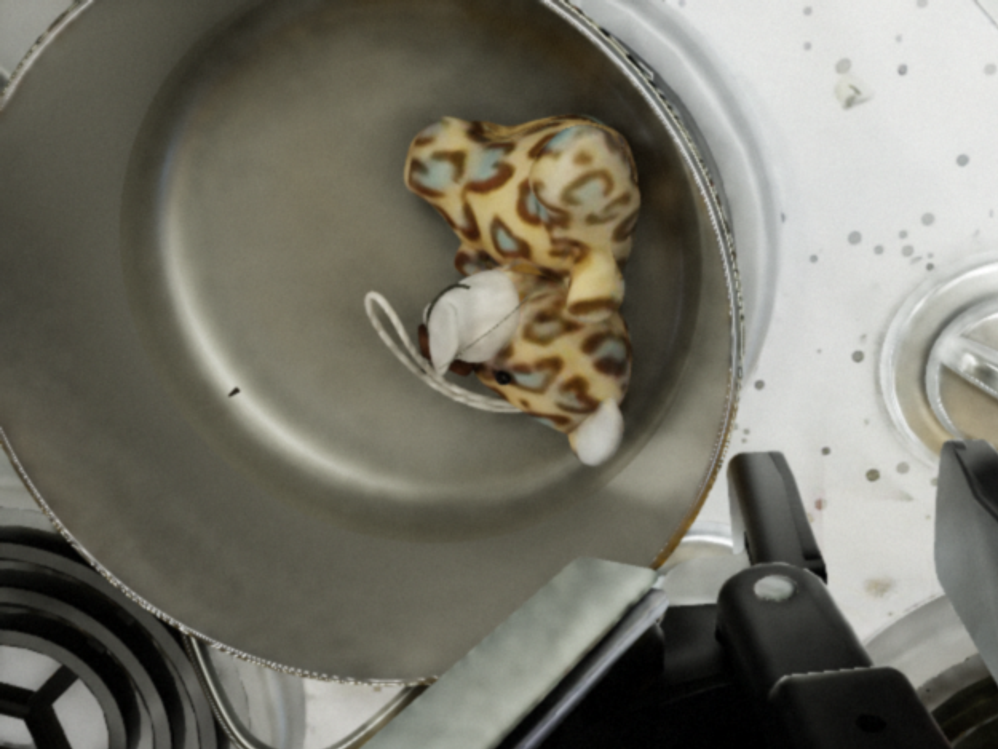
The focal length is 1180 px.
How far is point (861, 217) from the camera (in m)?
0.26
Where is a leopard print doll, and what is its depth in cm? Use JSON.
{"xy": [542, 336], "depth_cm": 21.7}
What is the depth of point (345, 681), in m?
0.21
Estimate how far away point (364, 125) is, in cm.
24.1
